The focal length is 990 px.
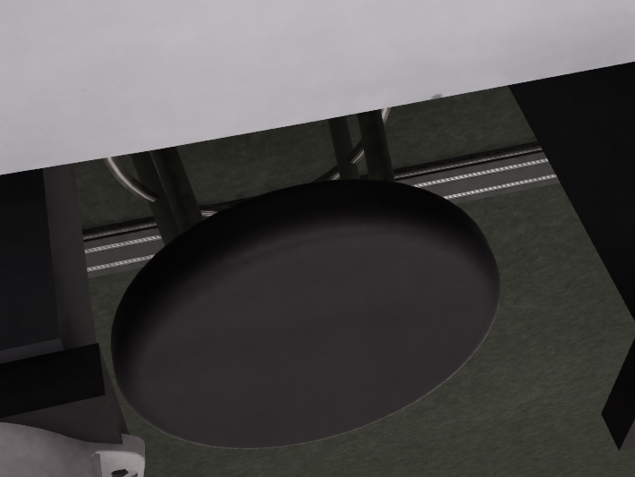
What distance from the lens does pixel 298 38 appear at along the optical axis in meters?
0.335

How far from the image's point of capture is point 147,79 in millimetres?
333

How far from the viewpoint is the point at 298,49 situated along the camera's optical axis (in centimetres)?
33.9

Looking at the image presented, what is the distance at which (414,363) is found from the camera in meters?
0.899

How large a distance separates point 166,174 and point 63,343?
1.348ft

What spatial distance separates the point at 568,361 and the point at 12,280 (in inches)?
66.63

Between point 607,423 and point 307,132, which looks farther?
point 307,132

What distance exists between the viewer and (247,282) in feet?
2.428

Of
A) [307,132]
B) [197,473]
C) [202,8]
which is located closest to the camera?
[202,8]

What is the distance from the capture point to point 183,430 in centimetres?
88.8

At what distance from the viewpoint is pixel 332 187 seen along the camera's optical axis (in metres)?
0.743

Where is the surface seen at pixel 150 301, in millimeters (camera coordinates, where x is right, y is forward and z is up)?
(-126, 751, -47)

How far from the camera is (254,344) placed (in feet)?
2.649

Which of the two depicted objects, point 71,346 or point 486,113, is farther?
point 486,113

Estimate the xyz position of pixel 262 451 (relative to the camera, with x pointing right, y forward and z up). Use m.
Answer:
(-0.108, 1.975, -0.420)

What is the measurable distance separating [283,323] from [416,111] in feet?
1.974

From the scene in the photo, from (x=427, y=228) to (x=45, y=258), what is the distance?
0.360 metres

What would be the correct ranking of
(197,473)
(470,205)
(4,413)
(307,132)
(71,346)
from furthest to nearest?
(197,473)
(470,205)
(307,132)
(71,346)
(4,413)

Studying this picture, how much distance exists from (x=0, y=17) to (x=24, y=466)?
209 mm

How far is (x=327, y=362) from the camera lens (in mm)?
858

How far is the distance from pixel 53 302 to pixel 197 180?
881mm

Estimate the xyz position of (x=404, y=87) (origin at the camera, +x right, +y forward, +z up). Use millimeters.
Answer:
(32, 366, 56)

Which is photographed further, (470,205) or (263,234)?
(470,205)
